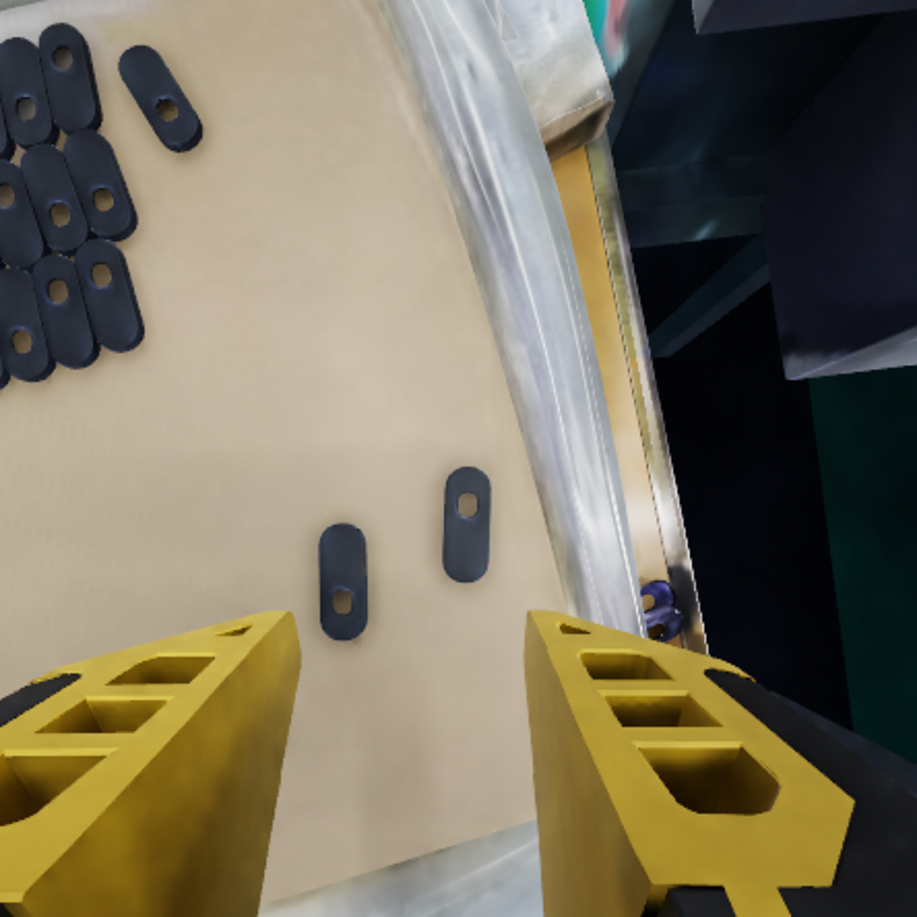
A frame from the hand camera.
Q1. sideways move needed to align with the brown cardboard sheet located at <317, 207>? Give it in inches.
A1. left: 2.0 inches

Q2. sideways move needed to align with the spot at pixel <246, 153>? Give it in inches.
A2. left: 3.2 inches

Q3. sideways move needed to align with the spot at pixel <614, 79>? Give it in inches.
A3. right: 4.0 inches

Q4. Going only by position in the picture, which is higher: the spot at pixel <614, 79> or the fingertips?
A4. the spot at pixel <614, 79>

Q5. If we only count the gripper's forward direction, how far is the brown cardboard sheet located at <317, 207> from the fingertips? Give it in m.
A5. approximately 0.179 meters

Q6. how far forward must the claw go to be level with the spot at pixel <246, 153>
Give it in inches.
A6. approximately 7.5 inches

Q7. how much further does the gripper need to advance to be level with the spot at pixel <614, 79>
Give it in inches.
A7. approximately 11.3 inches

